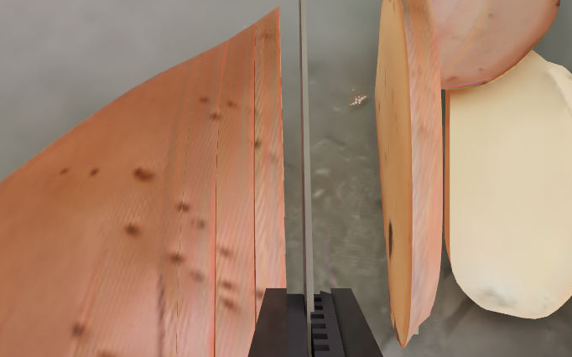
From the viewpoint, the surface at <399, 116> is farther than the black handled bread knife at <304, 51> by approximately 6.3 centimeters.
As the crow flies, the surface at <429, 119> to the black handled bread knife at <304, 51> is 6.2 centimeters.
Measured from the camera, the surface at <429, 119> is 18.3 centimeters away.
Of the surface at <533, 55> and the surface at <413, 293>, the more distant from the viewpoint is the surface at <533, 55>.
